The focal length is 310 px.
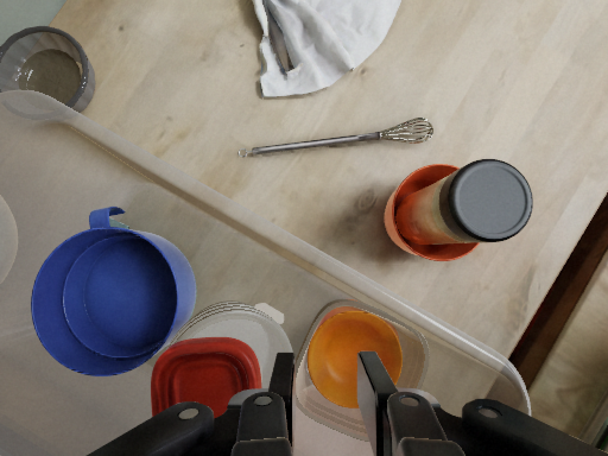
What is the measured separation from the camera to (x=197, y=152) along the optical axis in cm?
29.4

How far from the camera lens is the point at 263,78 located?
0.291m

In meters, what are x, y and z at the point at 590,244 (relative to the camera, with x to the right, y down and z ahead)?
(0.332, 0.019, 0.361)

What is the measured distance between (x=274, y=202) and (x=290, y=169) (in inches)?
1.36

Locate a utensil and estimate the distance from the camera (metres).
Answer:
[282, 52], 0.293 metres

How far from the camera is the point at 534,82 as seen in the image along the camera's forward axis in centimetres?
29.6

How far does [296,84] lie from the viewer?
0.292m

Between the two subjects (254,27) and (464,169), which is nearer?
(464,169)

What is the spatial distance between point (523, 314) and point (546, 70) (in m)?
0.231

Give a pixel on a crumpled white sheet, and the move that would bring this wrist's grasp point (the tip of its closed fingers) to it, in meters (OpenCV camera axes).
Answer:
(317,48), offset (0.004, -0.231, 0.164)

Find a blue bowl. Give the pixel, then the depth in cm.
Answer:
[94,331], 26.4 cm

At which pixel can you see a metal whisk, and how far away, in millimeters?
(297,145), 285 millimeters

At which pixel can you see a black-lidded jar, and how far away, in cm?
(412, 214), 24.0 cm

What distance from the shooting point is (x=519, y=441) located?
6.9 cm

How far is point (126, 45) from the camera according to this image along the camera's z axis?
30.1 cm

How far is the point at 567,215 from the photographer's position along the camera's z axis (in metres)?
0.288

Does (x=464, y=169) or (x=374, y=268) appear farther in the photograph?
(x=374, y=268)

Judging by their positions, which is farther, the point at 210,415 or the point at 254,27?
the point at 254,27

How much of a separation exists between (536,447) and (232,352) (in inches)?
6.14

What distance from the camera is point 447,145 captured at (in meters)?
0.293

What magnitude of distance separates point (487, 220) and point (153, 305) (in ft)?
0.857

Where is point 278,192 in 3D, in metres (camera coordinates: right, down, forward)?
(-0.024, -0.033, 0.291)
